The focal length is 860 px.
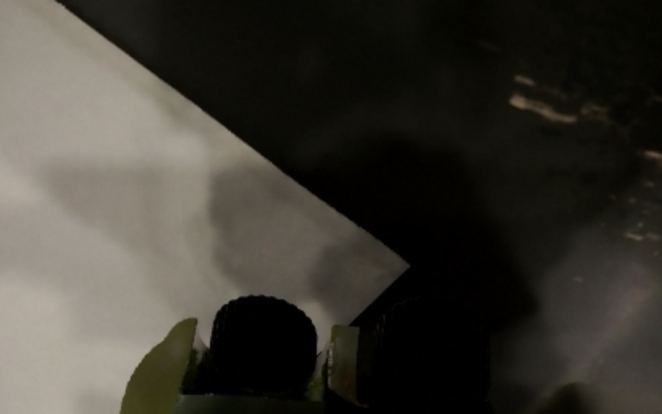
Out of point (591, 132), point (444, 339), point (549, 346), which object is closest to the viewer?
point (444, 339)

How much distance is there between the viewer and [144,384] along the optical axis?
0.184m

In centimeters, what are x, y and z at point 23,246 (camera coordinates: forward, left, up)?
(21.5, 7.8, -1.0)

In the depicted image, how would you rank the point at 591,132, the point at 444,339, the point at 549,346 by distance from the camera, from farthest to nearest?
the point at 549,346
the point at 591,132
the point at 444,339

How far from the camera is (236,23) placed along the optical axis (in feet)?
0.625

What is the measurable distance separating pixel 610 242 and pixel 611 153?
2.6 centimetres

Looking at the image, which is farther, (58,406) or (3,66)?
(58,406)

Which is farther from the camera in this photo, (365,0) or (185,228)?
(185,228)

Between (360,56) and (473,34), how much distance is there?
0.083ft

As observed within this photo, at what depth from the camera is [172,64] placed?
19.5 centimetres

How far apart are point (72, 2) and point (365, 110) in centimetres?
7.0

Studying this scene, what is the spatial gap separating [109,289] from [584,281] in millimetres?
126

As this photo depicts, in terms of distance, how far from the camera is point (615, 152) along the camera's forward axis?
211 millimetres

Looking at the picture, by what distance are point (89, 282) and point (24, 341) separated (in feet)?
0.094

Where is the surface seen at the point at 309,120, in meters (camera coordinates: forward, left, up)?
(0.203, 0.005, 0.020)

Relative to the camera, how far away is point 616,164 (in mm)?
213

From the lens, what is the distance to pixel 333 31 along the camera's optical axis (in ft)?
0.632

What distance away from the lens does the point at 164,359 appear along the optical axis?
189 mm

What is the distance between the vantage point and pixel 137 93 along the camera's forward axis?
195 millimetres

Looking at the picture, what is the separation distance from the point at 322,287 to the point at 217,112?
55 mm

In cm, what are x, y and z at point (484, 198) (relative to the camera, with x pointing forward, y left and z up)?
(21.6, -3.8, 0.2)

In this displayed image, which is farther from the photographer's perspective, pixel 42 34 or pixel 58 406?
pixel 58 406

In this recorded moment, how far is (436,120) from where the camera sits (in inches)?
8.06
